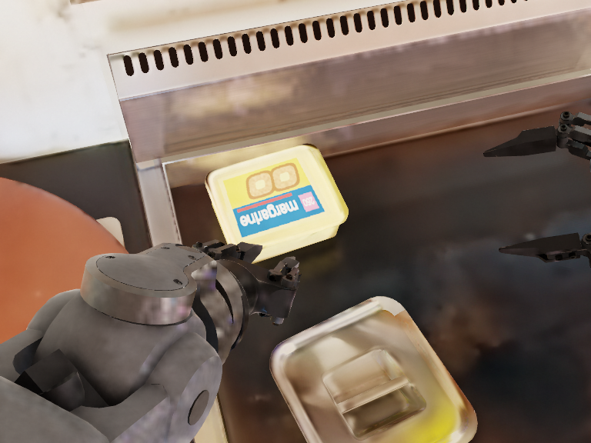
For this image, is the camera closer to pixel [7, 398] or not, when compared with pixel [557, 24]? (yes/no) yes
distance from camera to pixel [14, 278]? A rough figure will do. Use a full sentence. From the look of it, pixel [14, 278] is 82 cm from the camera.
Pixel [519, 235] is how far from the camera? A rough figure will do. Tell me briefly. The camera sees pixel [519, 235] at a depth of 80 cm.
Compute the depth difference, pixel [364, 29] minus pixel [125, 401]. A rough figure will do. Use a full sentence. The camera's distance to pixel [364, 29] is greater than its distance to pixel [125, 401] by 43 cm.
Is it more than 80 cm from the camera to pixel [167, 431]? (yes/no) no
